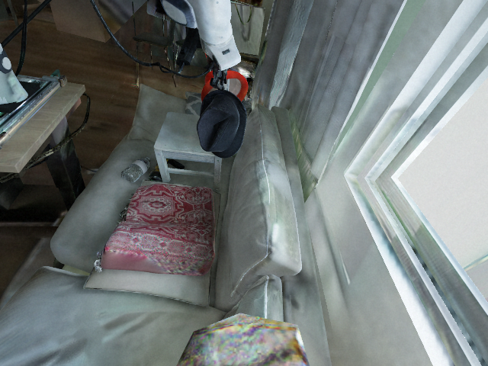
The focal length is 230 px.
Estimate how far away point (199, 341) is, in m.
0.417
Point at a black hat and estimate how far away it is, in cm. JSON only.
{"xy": [219, 105], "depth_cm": 80.3}
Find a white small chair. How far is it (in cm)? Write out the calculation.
Location: (185, 141)
Edge pixels: (154, 145), (213, 153)
Apparent size = sqrt((213 - 154)^2 + (153 - 145)^2) = 60 px
True size ≈ 25.3 cm
Distance from the camera = focal length * true size / apparent size = 230 * 25.3 / 60 = 97.0 cm
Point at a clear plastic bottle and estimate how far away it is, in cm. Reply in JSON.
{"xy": [126, 173], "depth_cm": 106.1}
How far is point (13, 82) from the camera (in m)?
0.738
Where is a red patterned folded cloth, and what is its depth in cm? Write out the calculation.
Location: (181, 240)
Edge pixels: (115, 227), (215, 231)
Apparent size = sqrt((215 - 115)^2 + (231 - 227)^2) = 100 px
True size ≈ 34.3 cm
Distance from the camera = focal length * true size / apparent size = 230 * 34.3 / 100 = 78.9 cm
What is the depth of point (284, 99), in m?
1.520
